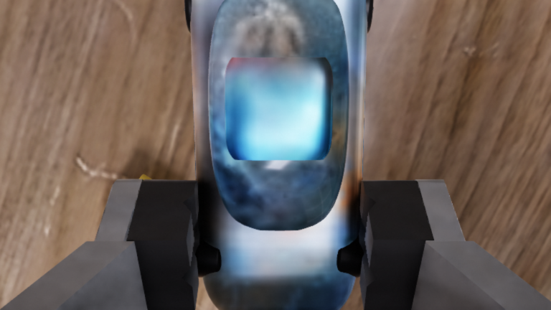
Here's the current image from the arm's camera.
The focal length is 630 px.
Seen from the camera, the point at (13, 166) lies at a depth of 22.9 cm.
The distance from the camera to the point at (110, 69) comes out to 22.1 cm.
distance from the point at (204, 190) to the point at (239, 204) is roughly 0.7 cm
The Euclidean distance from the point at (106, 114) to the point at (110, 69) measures 1.6 cm.
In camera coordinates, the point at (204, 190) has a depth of 11.1 cm.
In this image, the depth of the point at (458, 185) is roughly 23.2 cm.
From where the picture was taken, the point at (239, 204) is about 10.8 cm away.
